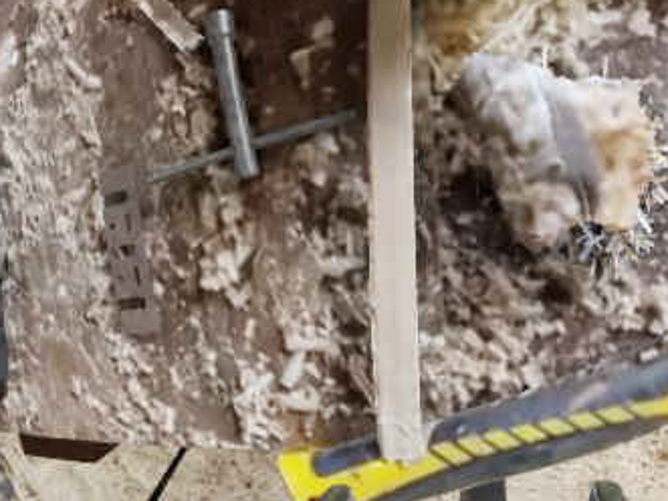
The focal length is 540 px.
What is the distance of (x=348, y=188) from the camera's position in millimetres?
226

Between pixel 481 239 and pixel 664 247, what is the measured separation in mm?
78

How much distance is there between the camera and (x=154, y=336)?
0.264m

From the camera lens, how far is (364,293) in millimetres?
230

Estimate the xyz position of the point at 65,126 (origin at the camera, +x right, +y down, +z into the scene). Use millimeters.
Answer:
(-148, -66, 266)

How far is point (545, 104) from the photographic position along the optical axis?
6.79 inches

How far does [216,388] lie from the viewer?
0.258m

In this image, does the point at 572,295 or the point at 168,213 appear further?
the point at 168,213

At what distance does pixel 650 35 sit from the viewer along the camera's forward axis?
18.3cm

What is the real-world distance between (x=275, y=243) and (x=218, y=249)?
2.9cm

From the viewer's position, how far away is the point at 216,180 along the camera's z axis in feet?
0.798

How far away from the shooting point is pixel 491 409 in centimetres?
20.5

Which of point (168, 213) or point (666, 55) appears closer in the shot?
point (666, 55)

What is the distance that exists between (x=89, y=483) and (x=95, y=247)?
127.3cm

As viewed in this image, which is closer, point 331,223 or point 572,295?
point 572,295

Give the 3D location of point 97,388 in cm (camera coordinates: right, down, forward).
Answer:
(-13.6, 7.4, 28.1)

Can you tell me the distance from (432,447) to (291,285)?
0.302ft
